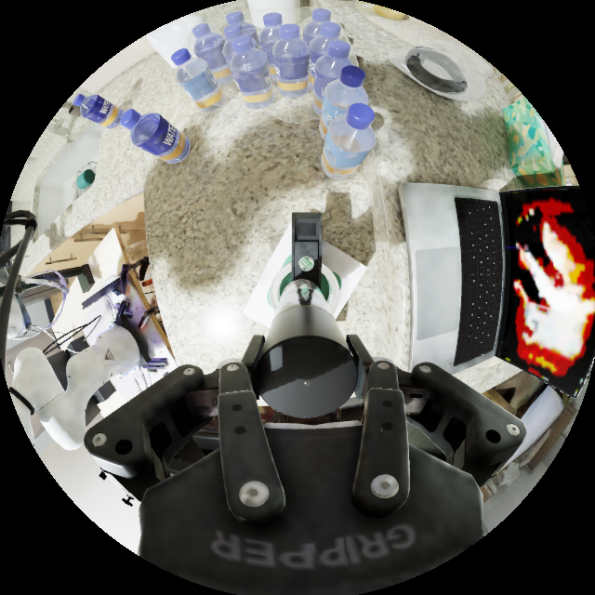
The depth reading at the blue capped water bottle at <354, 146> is 8.1in.
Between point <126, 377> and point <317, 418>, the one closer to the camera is point <126, 377>.
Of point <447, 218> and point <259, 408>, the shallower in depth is point <447, 218>.
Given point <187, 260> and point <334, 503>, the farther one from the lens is point <187, 260>.
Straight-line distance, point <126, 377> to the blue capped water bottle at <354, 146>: 38.4in.
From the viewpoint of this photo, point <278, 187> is 13.5in away.
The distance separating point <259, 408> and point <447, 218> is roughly 66.4in.
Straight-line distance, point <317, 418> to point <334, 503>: 69.3in.
